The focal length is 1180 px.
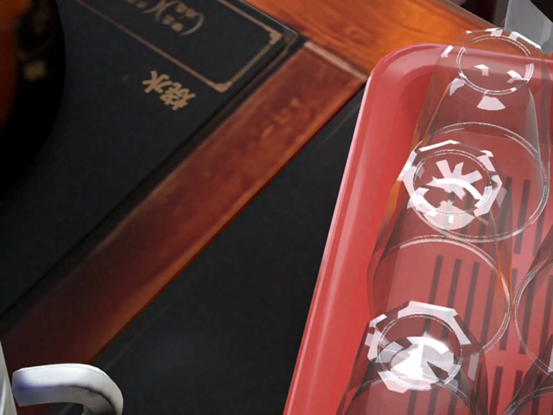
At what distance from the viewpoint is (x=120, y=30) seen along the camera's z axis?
473mm

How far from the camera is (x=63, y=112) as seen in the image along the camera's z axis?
451mm

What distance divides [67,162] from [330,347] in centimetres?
15.0

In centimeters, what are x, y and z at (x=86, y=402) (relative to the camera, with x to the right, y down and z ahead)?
(-5.1, 5.2, 31.6)

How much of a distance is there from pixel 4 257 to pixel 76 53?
0.10m

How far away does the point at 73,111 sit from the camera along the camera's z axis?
451mm

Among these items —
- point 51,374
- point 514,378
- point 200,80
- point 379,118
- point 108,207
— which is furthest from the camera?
point 200,80

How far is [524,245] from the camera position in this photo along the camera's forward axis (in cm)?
37.1

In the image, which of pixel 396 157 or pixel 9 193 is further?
pixel 9 193

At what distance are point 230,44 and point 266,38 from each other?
0.047ft

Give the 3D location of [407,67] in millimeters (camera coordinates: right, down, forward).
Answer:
(43, -46, 389)

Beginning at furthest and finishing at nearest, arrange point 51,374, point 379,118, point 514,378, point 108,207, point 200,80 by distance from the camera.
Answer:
point 200,80
point 108,207
point 379,118
point 514,378
point 51,374

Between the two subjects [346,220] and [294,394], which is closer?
[294,394]

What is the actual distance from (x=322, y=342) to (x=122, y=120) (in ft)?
0.49

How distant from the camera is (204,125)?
0.45 m

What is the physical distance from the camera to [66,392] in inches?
12.32

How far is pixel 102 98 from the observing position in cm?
45.4

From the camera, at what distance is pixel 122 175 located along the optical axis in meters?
0.43

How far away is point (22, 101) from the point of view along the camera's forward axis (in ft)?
1.33

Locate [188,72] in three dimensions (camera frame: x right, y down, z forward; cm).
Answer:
(-3.4, -5.3, 45.9)

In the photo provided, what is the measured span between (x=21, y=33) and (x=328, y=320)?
147mm

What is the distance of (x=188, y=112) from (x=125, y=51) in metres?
0.04

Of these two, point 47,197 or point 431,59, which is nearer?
point 431,59
